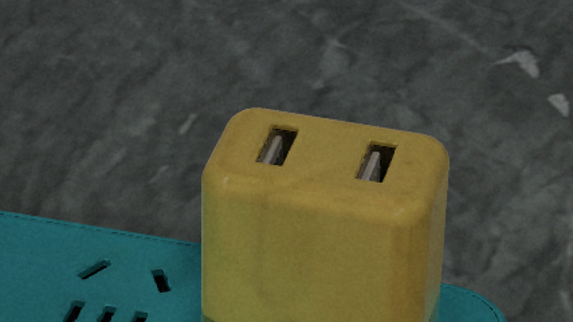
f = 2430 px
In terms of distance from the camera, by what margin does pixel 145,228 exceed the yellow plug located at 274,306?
9.5 cm

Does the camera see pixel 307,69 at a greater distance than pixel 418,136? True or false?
true

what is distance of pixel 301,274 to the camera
43.0 cm

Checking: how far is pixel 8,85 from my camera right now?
56.4 cm

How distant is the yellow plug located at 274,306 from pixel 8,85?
15.0 cm

